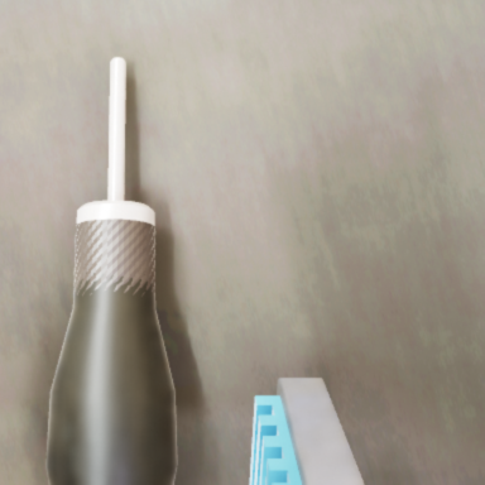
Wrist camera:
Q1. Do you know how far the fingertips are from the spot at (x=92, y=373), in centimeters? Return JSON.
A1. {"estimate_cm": 1.8}

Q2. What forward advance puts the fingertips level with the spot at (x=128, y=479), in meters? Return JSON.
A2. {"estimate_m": 0.008}

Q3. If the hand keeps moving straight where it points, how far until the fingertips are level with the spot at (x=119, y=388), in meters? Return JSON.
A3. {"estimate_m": 0.016}

